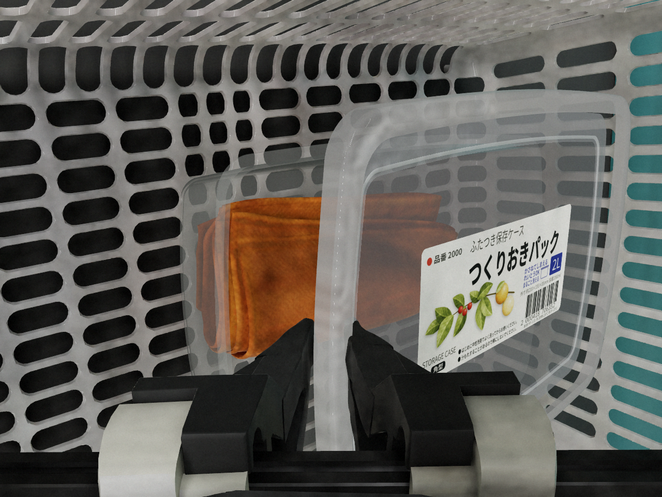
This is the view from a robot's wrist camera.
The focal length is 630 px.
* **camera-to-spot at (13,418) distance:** 28.6 centimetres.
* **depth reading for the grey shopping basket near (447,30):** 33.4 centimetres.
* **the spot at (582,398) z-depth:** 59.1 centimetres.
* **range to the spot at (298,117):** 34.0 centimetres.
